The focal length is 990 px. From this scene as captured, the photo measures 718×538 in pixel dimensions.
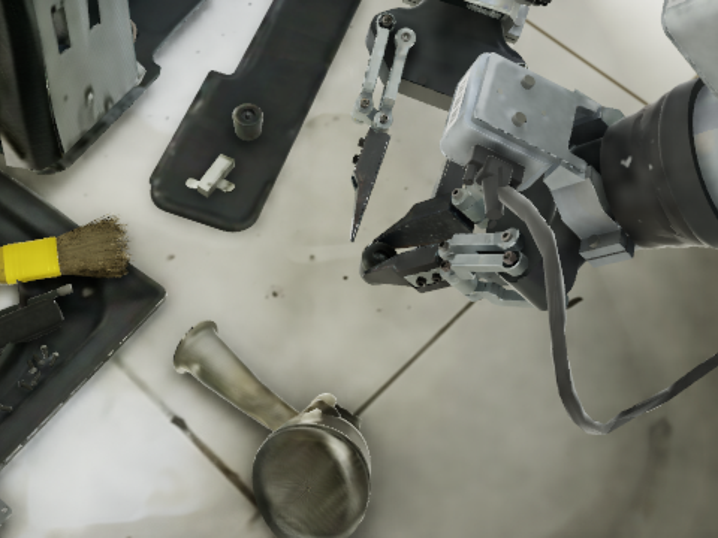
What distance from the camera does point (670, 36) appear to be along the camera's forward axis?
12.46 inches

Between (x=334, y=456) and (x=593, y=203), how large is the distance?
0.21 m

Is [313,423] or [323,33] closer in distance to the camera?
[313,423]

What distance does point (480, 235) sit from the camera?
438 millimetres

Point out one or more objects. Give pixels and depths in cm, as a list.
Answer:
- black handled screwdriver (38, 323): 58.5 cm
- black square tray (118, 307): 60.3 cm

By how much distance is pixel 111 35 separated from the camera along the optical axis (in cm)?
60.2

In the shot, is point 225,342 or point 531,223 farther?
point 225,342

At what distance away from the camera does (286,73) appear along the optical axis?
710mm

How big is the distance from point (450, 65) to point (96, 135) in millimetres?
251

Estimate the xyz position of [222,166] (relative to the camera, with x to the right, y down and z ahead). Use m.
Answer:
(-0.091, -0.068, 0.655)

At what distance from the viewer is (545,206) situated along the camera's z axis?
0.43 meters

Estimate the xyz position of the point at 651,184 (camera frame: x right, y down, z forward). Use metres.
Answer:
(0.112, -0.032, 0.376)

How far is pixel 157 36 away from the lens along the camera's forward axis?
70.1 cm

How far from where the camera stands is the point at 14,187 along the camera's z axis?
0.64 meters

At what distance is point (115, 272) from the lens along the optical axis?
2.002 feet

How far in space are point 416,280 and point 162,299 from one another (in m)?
0.20

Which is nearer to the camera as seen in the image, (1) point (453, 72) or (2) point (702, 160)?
(2) point (702, 160)

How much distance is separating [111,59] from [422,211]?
9.57 inches
